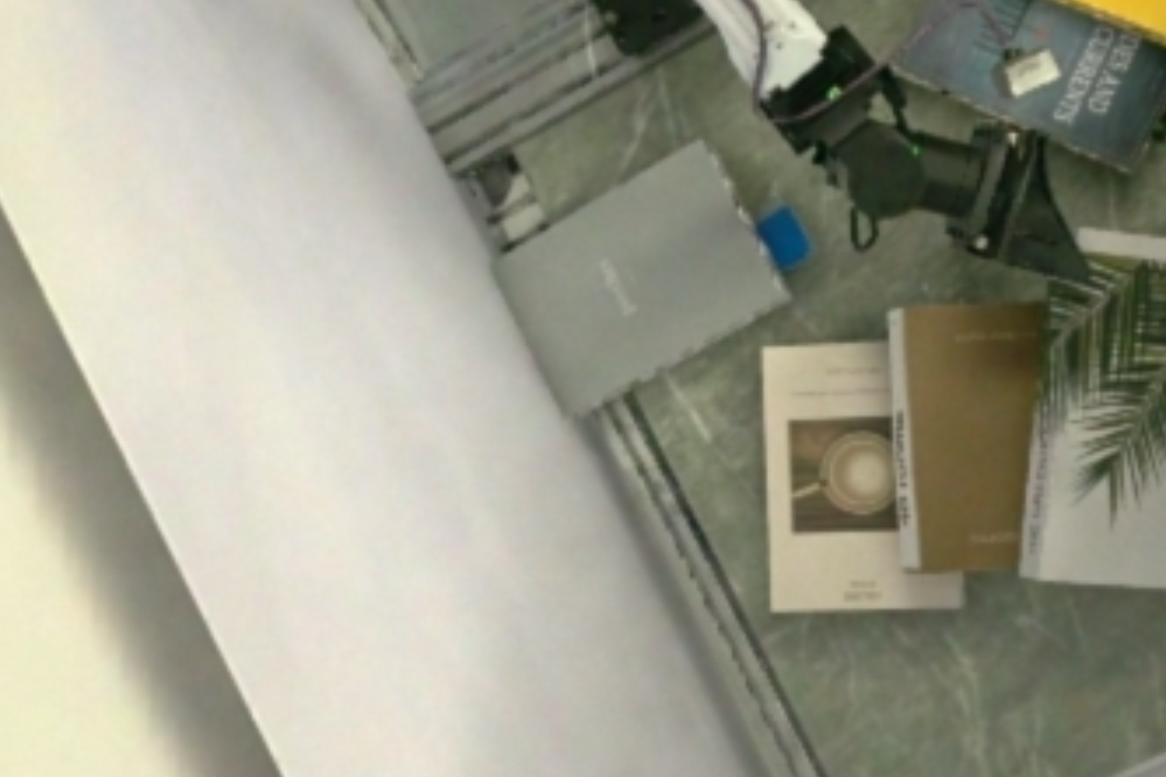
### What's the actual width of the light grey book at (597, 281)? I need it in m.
0.16 m

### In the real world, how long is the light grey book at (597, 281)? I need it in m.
0.22 m

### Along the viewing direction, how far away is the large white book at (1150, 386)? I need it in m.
1.55 m

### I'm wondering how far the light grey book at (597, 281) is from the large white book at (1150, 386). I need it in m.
0.46 m

